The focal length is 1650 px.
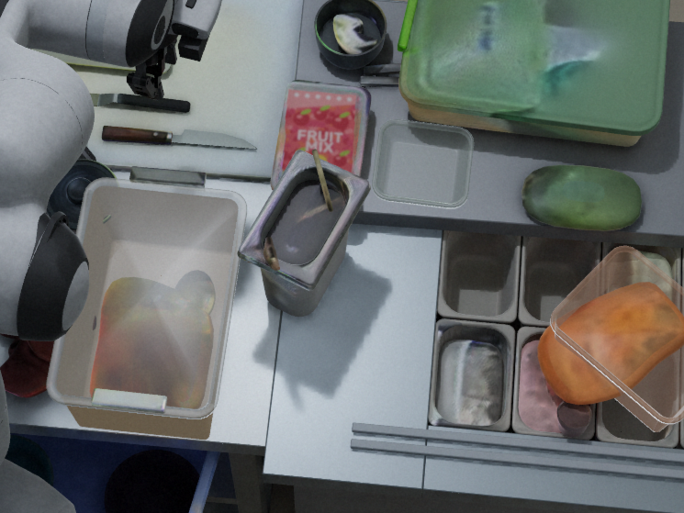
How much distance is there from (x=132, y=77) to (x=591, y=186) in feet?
2.12

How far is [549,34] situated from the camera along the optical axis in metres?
2.27

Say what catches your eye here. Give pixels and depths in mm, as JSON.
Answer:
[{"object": "small clear box", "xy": [406, 156], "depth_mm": 2274}, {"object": "beige plastic box", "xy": [143, 419], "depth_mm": 2076}]

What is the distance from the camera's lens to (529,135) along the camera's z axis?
229.0cm

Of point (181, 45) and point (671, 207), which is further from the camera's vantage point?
point (671, 207)

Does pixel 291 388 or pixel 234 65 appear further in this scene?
pixel 234 65

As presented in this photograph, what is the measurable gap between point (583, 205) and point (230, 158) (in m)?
0.49

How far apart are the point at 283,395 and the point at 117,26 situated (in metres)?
0.61

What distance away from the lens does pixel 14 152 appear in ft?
4.92

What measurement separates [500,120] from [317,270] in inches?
14.83

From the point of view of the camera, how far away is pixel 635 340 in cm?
213.5

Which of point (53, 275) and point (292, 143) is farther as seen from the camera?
point (292, 143)

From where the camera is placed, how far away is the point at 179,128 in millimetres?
2319

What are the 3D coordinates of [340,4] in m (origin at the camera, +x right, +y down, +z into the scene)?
(-0.003, -0.356, 2.329)

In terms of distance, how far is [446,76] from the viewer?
2237 mm

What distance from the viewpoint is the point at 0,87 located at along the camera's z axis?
1559mm

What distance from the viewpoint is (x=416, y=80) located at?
87.95 inches

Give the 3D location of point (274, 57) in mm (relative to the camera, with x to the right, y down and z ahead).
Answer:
(-96, -285, 2367)
